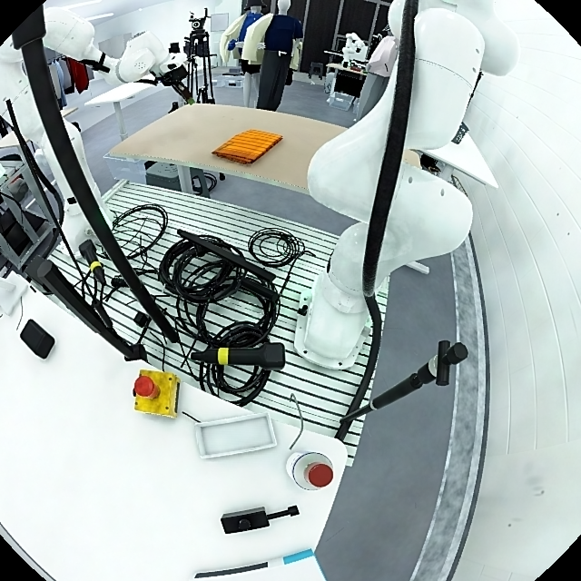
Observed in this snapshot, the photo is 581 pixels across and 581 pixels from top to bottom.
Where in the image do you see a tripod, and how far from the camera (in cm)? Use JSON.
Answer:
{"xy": [197, 32], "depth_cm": 109.8}

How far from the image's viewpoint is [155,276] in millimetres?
628

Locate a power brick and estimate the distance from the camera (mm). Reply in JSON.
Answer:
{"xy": [38, 344], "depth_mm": 366}

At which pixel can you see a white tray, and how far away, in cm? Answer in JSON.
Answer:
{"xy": [250, 434], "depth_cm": 39.3}

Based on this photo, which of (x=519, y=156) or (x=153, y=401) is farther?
(x=519, y=156)

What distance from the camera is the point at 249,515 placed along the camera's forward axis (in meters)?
0.291

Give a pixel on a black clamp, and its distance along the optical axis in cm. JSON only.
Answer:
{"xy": [236, 524], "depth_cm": 28.0}

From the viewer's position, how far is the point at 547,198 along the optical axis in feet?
3.460

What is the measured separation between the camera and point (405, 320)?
1.552m

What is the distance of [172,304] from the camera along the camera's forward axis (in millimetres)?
590

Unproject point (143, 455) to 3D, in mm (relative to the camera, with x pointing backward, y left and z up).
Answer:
(-343, 256, -288)

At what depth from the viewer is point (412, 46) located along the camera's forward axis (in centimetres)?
18.6

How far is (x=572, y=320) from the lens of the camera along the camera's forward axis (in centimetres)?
75.8

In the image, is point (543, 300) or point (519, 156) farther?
point (519, 156)

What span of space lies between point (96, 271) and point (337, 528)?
1.435 metres

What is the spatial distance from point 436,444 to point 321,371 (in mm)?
1170

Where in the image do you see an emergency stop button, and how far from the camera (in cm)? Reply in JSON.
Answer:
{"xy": [152, 396], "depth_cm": 34.2}

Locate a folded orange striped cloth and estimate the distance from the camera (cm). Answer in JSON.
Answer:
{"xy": [261, 142], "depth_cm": 79.0}

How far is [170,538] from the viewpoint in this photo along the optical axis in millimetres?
264

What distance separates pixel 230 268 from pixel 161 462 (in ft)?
1.493

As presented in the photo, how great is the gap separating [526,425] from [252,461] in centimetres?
145.5

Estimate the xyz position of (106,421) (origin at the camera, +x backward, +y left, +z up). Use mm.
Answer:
(-360, 343, -245)

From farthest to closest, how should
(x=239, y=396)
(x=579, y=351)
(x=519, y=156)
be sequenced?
(x=519, y=156) → (x=579, y=351) → (x=239, y=396)
